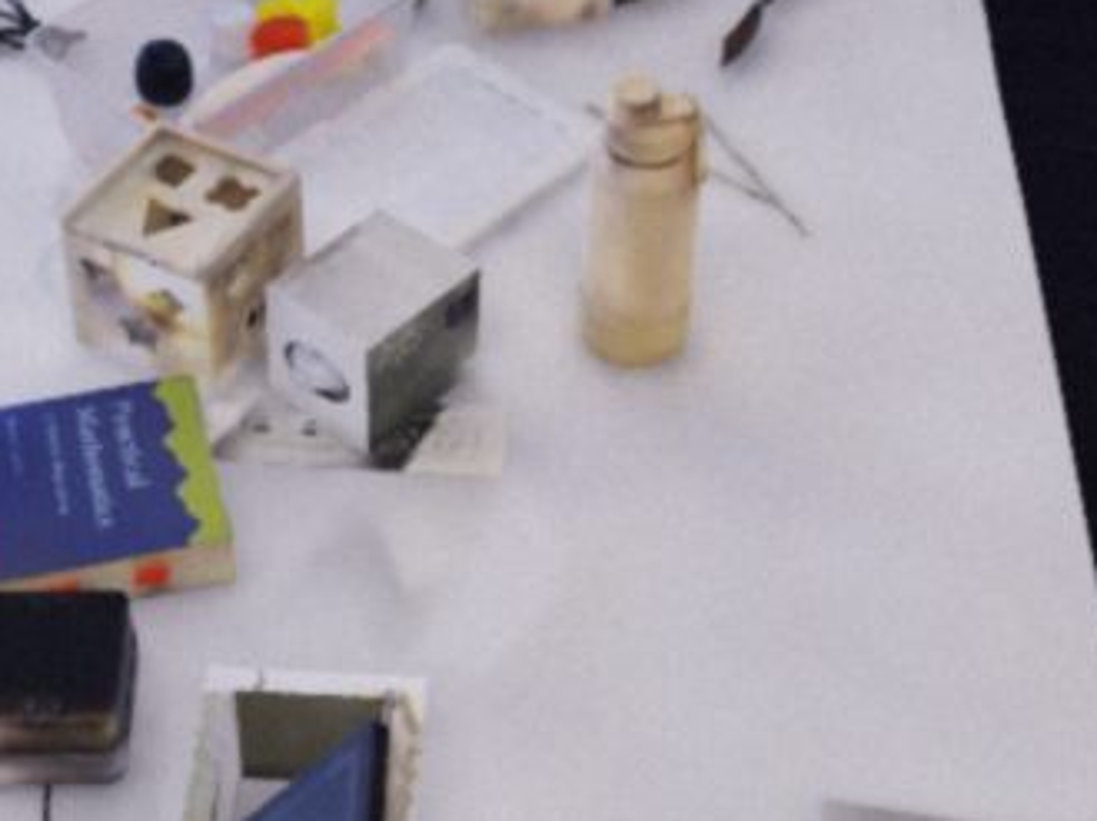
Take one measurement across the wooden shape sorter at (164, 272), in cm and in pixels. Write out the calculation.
True span ~ 19.7 cm
Edge pixels: (126, 361), (221, 140)
Span in pixels = sqrt((221 - 126)**2 + (361 - 140)**2) = 241 px
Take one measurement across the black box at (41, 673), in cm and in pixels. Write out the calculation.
True span ~ 13.5 cm
Edge pixels: (41, 592), (41, 784)
Span in pixels = 784 - 592 = 192 px
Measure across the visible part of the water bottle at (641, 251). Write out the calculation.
True span ~ 9.0 cm
Edge pixels: (582, 247), (694, 255)
Span in pixels = sqrt((694 - 582)**2 + (255 - 247)**2) = 112 px
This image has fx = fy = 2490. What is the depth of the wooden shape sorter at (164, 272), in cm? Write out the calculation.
Depth = focal length * true span / span in pixels = 2490 * 19.7 / 241 = 203.5 cm
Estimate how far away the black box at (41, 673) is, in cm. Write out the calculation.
Depth = focal length * true span / span in pixels = 2490 * 13.5 / 192 = 175.1 cm
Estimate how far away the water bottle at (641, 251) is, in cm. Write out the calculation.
Depth = focal length * true span / span in pixels = 2490 * 9.0 / 112 = 200.1 cm
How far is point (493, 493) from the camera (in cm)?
195.7
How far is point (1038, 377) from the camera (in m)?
2.073
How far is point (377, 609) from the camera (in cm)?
186.7
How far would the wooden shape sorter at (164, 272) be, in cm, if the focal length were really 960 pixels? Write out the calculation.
Depth = focal length * true span / span in pixels = 960 * 19.7 / 241 = 78.5 cm
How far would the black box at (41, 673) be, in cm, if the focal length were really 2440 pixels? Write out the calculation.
Depth = focal length * true span / span in pixels = 2440 * 13.5 / 192 = 171.6 cm
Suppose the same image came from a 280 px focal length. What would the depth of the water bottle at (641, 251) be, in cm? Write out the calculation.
Depth = focal length * true span / span in pixels = 280 * 9.0 / 112 = 22.5 cm
